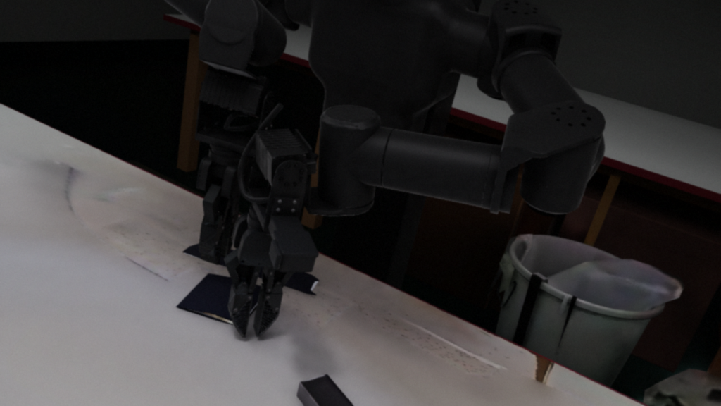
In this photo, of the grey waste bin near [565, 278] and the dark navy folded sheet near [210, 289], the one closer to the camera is the dark navy folded sheet.
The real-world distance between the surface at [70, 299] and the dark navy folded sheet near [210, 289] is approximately 0.188 metres.
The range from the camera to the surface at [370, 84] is 1.019 metres.
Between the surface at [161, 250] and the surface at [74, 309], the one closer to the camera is the surface at [74, 309].
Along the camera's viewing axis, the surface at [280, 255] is 0.628 metres out.
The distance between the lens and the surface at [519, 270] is 1.942 metres.
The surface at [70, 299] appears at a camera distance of 0.805 metres.
